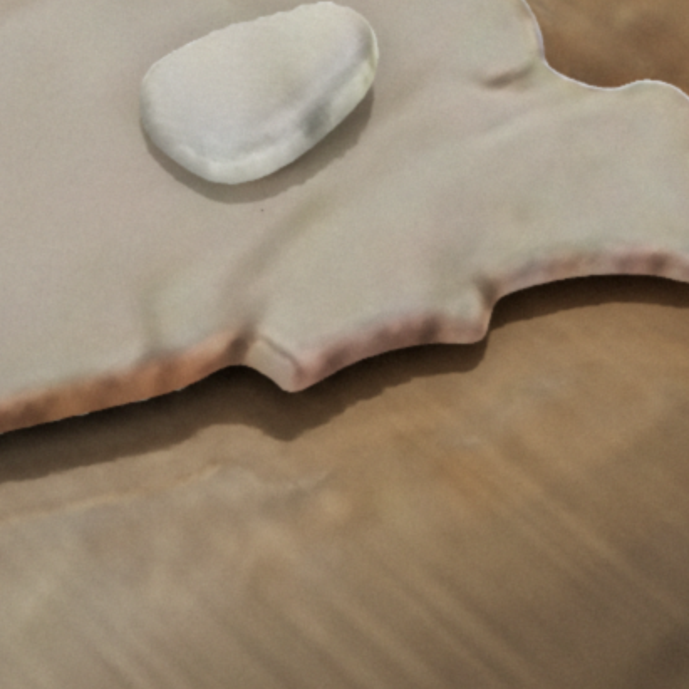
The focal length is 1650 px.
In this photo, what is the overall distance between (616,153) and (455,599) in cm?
6.6

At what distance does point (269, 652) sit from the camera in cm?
19.5

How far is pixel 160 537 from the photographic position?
202mm

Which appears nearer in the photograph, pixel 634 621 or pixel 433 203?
pixel 634 621

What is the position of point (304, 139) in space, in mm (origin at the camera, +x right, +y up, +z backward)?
(-5, 27, -218)

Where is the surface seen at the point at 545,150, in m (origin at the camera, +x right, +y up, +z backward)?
(0.027, 0.026, -0.224)

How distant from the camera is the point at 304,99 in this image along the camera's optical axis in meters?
0.219

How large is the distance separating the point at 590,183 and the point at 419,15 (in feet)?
0.119

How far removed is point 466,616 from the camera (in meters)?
0.198

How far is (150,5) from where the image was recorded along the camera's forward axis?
0.234 metres

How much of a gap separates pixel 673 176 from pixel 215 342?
67 millimetres

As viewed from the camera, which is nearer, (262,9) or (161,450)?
(161,450)

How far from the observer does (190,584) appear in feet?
0.653

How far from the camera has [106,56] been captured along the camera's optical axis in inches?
9.00

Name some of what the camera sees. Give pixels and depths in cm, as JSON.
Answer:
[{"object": "small white dough scrap", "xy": [264, 119], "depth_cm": 21.8}]

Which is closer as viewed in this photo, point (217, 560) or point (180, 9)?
point (217, 560)

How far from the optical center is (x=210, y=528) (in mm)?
202
